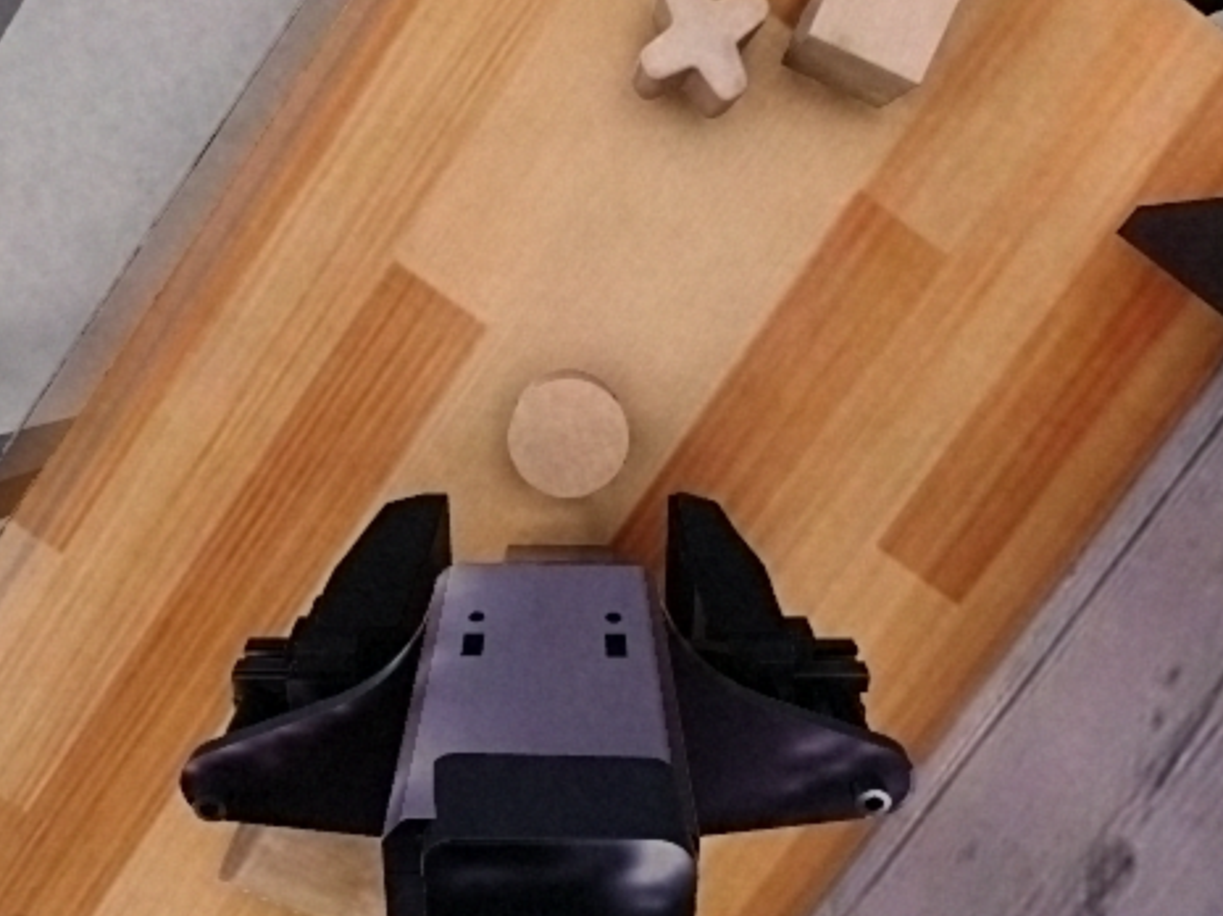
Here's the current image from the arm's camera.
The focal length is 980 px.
Is the plain wooden cylinder seen at <569, 430> small enough across to fit a 2in opening? Reply YES or NO. YES
Depth estimate for the plain wooden cylinder seen at <569, 430>, please. A rough figure will do. Tell me briefly. About 9in from the camera.
